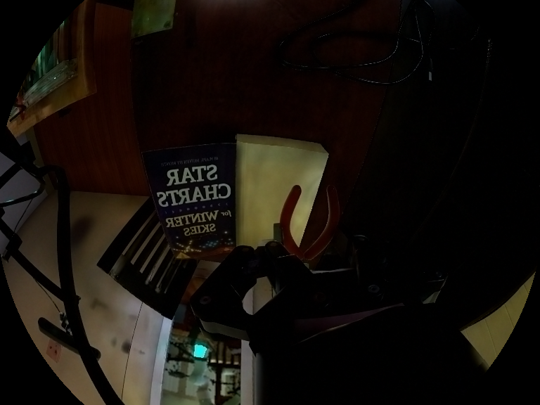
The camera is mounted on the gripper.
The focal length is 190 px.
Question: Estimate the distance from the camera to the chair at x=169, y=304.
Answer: 20.3 inches

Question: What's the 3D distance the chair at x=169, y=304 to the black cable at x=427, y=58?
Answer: 33.6 inches

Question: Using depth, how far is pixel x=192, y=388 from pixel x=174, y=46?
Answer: 35.8 inches

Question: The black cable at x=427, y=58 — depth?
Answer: 5.1 inches

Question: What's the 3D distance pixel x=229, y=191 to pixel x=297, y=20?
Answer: 8.8 inches

